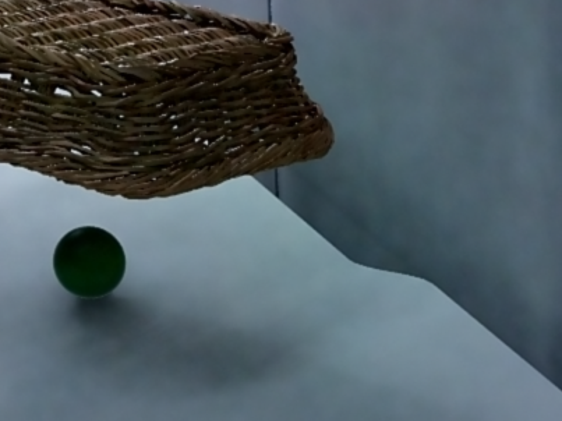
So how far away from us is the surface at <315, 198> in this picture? The surface at <315, 198> appears at a camera distance of 235 cm.
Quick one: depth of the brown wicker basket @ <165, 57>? The distance between the lens and the brown wicker basket @ <165, 57> is 199 cm.
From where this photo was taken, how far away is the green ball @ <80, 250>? The picture puts the green ball @ <80, 250> at a depth of 211 cm.
